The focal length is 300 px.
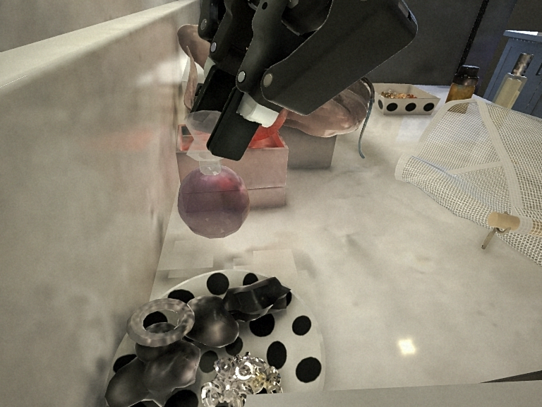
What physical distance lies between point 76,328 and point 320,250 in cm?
18.3

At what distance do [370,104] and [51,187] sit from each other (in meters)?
0.312

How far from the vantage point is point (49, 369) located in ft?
0.305

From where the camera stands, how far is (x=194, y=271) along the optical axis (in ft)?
0.748

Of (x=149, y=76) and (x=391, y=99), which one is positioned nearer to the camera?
(x=149, y=76)

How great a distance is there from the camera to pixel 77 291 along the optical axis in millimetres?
111

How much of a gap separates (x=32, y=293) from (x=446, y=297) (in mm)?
241

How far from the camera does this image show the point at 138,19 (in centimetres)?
22.1

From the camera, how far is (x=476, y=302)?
0.219 metres

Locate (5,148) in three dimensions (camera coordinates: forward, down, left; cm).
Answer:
(7.6, -1.4, 6.7)

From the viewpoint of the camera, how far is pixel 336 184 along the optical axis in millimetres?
343

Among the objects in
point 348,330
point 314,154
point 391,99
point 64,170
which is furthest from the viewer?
point 391,99

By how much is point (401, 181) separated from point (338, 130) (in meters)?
0.108

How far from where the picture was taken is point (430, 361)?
18.1 cm

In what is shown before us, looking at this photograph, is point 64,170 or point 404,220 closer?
point 64,170

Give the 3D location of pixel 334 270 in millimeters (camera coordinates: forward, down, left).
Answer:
(237, 52, -49)

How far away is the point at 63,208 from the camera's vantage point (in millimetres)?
103
